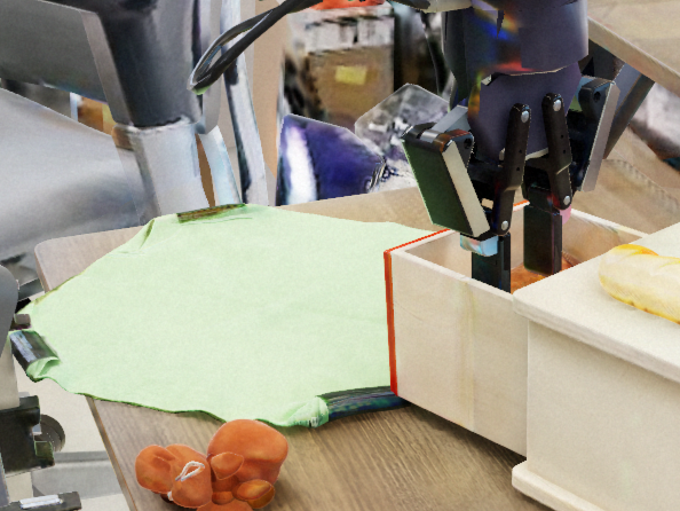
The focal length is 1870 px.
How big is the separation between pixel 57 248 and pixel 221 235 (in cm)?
11.3

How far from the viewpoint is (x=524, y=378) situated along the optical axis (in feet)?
3.130

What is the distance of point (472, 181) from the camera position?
0.965 metres

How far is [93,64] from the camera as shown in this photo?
2130mm

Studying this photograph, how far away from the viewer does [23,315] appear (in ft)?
3.689

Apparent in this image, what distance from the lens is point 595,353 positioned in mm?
892

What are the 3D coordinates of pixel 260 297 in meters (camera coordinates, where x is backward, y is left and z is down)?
(-1.201, 0.051, 0.027)

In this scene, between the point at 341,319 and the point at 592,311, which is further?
the point at 341,319

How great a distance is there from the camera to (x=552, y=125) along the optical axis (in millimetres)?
959

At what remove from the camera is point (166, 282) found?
1228 millimetres

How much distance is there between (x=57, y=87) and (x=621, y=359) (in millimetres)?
1408

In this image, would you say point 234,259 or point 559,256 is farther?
point 234,259

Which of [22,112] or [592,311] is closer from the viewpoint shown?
[592,311]

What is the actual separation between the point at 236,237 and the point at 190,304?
0.365 feet

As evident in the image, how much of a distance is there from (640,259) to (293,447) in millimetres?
232

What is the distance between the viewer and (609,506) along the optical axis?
916 mm

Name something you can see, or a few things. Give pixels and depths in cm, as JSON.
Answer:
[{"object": "orange plush toy", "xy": [242, 473], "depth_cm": 94.7}]

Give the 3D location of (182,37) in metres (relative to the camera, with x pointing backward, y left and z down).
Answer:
(-1.787, 0.150, -0.208)
